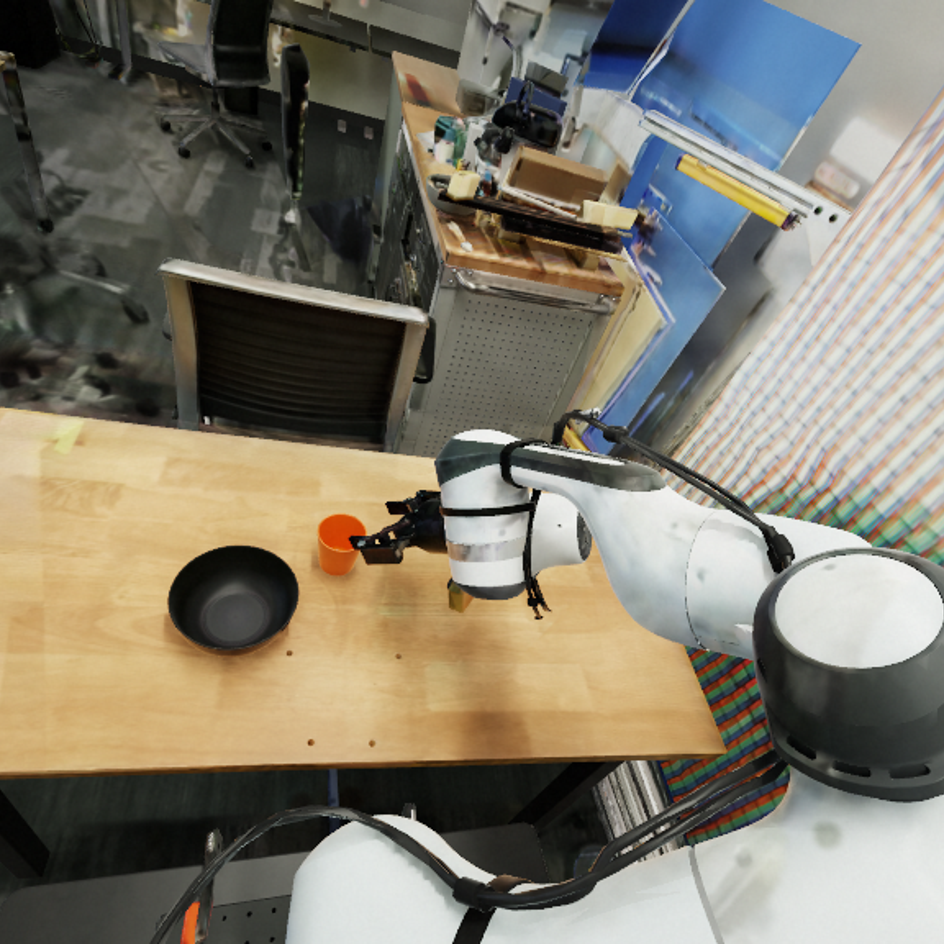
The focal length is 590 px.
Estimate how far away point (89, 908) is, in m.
0.614
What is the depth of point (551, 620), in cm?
102.1
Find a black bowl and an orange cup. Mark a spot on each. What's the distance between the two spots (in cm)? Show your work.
Black bowl: at (251, 602), depth ≈ 88.7 cm
Orange cup: at (333, 553), depth ≈ 90.5 cm
Gap in the image plane ≈ 14.0 cm
Depth gap = 90.5 − 88.7 = 1.8 cm
Total distance = √(gap in the image plane² + depth gap²) = √(14.0² + 1.8²) = 14.1 cm
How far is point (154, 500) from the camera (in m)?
0.973
